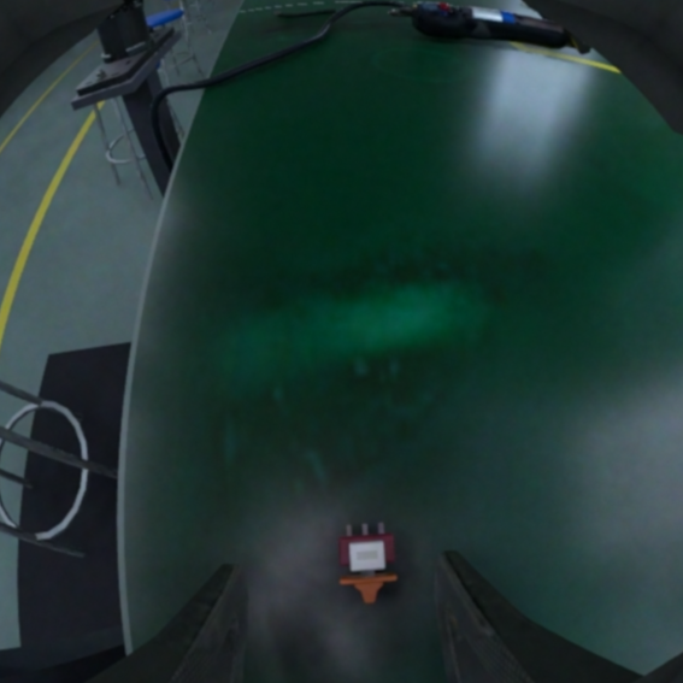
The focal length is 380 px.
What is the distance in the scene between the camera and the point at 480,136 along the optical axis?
7.91 inches

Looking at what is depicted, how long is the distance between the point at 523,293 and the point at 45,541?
0.88 metres

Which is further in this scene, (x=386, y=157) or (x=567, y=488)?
(x=386, y=157)

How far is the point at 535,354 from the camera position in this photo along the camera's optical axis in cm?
13.0

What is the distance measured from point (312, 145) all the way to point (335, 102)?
5.8cm

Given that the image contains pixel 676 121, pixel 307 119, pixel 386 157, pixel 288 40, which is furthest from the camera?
pixel 288 40

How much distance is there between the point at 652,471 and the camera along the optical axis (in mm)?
105

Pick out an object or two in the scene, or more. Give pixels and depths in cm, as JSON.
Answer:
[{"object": "black electric screwdriver", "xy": [436, 22], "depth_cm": 27.5}]

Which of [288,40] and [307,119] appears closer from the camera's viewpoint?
[307,119]

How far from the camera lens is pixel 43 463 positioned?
0.74 meters

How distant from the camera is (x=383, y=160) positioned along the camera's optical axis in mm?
186

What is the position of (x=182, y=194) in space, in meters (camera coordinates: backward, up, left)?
(-0.178, 0.076, 0.084)

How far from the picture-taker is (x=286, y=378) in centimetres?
12.8

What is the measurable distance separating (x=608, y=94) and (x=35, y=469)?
51.20 inches

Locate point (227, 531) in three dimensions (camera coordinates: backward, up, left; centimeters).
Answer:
(-10.3, -5.9, 3.4)

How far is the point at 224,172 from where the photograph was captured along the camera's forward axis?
18.5 centimetres

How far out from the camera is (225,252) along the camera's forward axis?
15.6cm

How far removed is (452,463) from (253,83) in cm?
29.3
